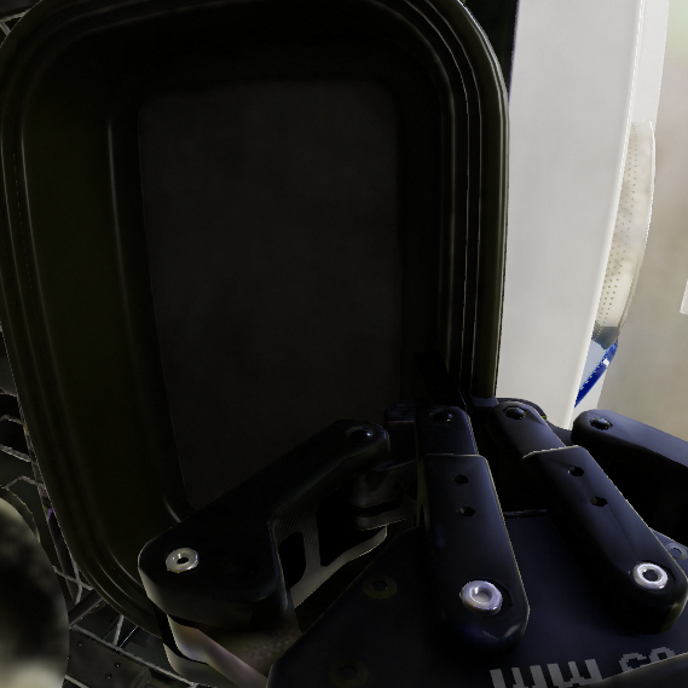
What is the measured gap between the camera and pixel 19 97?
0.15 m

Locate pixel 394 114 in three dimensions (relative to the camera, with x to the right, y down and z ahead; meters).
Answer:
(0.015, -0.068, 0.165)

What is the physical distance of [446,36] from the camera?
11.5 centimetres

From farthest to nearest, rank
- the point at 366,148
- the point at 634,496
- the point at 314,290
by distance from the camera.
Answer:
the point at 314,290, the point at 366,148, the point at 634,496

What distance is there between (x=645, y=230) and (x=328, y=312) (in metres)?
0.41

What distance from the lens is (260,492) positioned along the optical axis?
0.10m

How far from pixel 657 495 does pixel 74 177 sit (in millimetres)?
194

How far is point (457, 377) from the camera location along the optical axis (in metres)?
0.15

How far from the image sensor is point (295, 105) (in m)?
0.17

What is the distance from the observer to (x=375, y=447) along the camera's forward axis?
0.378 feet

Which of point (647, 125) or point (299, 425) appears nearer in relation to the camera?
point (299, 425)

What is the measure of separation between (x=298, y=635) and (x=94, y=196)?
6.50 inches

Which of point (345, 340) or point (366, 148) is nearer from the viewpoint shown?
point (366, 148)

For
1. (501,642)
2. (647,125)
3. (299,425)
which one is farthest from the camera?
(647,125)

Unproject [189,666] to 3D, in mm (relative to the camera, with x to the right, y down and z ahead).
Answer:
(-27, 54, 87)

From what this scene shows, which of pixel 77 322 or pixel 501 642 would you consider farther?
pixel 77 322

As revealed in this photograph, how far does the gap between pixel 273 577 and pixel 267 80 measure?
147mm

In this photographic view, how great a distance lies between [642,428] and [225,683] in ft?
0.33

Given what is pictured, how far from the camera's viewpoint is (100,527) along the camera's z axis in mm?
212

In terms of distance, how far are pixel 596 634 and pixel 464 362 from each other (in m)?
0.08

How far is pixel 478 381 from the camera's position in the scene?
0.14 meters

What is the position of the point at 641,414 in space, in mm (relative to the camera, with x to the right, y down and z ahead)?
(448, 101, 810)

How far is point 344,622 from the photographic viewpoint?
7.7 centimetres
